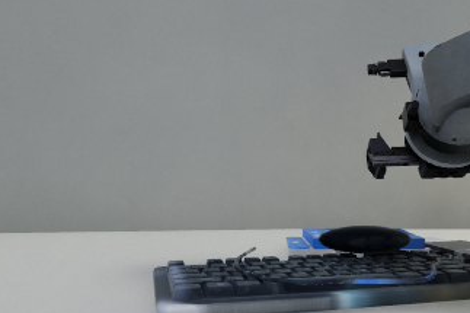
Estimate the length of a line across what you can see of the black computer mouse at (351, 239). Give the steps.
Real size ≈ 10.0 cm
Opposite edges: (317, 239), (411, 239)
Apparent size = 411 - 317 = 94 px
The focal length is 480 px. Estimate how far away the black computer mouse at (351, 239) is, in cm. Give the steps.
Distance = focal length × real size / apparent size = 480 × 10.0 / 94 = 51.1 cm
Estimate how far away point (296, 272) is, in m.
0.43
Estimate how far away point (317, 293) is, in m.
0.38
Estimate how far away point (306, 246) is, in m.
0.59
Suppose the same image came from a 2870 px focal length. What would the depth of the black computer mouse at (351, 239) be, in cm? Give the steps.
Distance = focal length × real size / apparent size = 2870 × 10.0 / 94 = 305.3 cm
